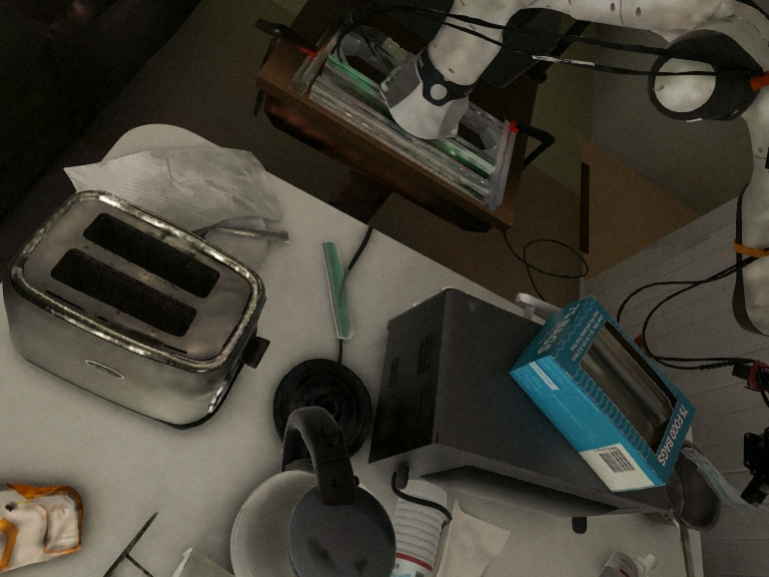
Operator: What's the minimum gripper opening that fits around the silver toaster at 125,330?
A. 173 millimeters
B. 280 millimeters
Robot: B.
Operator: Quick check: width of the blue box at 625,408?
A. 145 millimeters
B. 57 millimeters
C. 36 millimeters
D. 91 millimeters
Robot: A.
Operator: Which lies at the greater depth: the silver toaster at 125,330 or the black box-shaped appliance at 505,441?
A. the black box-shaped appliance
B. the silver toaster
Robot: A.
Operator: How far is the blue box at 625,408 to the black box-shaped appliance at 505,441?
A. 167 millimeters
B. 91 millimeters
C. 49 millimeters
D. 306 millimeters
Robot: A.
Operator: Tell me the distance from the viewpoint to the blue box at 625,408.
A. 383 millimeters
B. 1009 millimeters
C. 621 millimeters
D. 236 millimeters
Robot: C.
